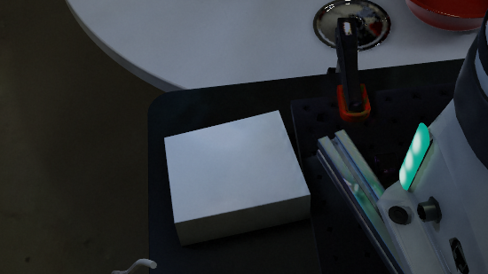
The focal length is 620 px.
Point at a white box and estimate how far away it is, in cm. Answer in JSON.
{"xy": [261, 170], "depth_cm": 51.5}
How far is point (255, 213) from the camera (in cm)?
50.5
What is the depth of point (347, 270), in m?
0.488
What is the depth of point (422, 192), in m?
0.444
